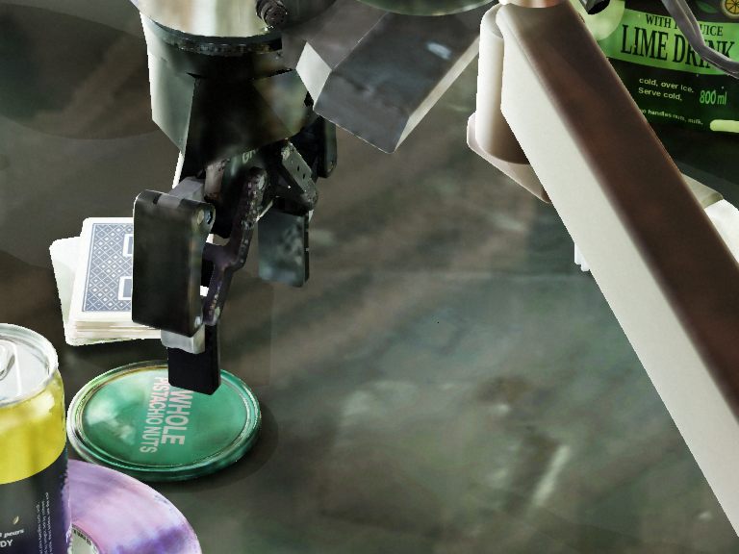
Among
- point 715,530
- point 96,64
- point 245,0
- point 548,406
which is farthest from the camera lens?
point 96,64

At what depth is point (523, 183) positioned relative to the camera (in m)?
0.62

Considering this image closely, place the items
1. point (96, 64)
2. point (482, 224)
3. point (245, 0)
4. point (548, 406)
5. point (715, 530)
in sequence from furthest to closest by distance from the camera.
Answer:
1. point (96, 64)
2. point (482, 224)
3. point (548, 406)
4. point (715, 530)
5. point (245, 0)

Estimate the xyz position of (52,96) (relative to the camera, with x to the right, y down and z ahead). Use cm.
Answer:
(-17.4, -9.9, 148.8)

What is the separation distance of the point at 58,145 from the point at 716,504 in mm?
442

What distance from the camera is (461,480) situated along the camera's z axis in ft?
3.94

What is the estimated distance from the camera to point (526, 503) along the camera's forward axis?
46.71 inches

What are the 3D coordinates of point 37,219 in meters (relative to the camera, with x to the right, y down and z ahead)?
(-0.169, -0.029, 1.380)

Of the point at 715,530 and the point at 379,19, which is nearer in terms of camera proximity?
the point at 379,19

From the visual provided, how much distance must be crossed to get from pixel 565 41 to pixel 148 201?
51.1 centimetres

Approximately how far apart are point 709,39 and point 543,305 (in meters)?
0.20

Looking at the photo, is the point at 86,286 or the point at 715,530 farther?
the point at 86,286

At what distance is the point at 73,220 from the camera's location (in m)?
1.38

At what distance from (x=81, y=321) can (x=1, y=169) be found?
17.9 cm

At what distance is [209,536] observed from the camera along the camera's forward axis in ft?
3.82

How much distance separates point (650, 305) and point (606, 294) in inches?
1.14

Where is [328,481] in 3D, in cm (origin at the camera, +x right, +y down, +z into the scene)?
(-1.8, 9.0, 119.8)

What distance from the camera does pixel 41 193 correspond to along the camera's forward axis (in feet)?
4.60

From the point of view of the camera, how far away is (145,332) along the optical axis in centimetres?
127.4

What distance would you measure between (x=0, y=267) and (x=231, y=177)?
26.2 centimetres

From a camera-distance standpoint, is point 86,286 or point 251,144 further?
point 86,286

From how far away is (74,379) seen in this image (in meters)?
1.26

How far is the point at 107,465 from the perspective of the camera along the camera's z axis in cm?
119.9
